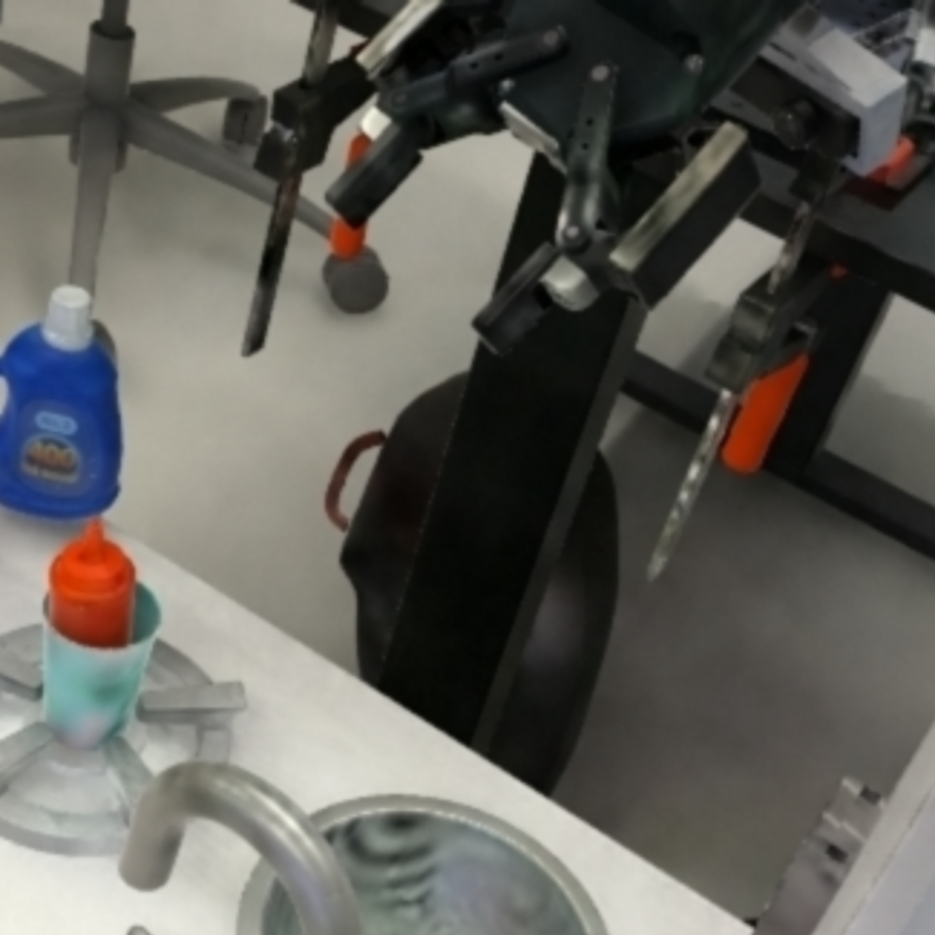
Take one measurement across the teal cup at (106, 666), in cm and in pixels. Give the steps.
Actual size ~ 4.3 cm
Opposite edges: (43, 666), (146, 666)
Size in pixels = 146 - 43 = 103 px
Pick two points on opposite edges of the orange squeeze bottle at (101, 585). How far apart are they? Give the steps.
Actual size ~ 3.5 cm
Opposite edges: (48, 585), (134, 585)
Size in pixels = 134 - 48 = 86 px
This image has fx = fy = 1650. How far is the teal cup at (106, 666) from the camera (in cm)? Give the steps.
Distance from the camera = focal length * actual size / size in pixels = 1650 * 4.3 / 103 = 68.9 cm
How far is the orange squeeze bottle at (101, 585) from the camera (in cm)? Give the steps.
Distance from the camera = focal length * actual size / size in pixels = 1650 * 3.5 / 86 = 67.2 cm
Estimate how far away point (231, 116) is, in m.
2.123
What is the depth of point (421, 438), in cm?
123.3
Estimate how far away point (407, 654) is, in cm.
110.7
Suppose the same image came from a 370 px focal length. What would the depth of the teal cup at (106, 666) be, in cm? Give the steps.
Distance from the camera = focal length * actual size / size in pixels = 370 * 4.3 / 103 = 15.4 cm
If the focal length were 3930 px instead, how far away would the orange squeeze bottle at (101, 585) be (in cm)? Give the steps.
Distance from the camera = focal length * actual size / size in pixels = 3930 * 3.5 / 86 = 159.9 cm
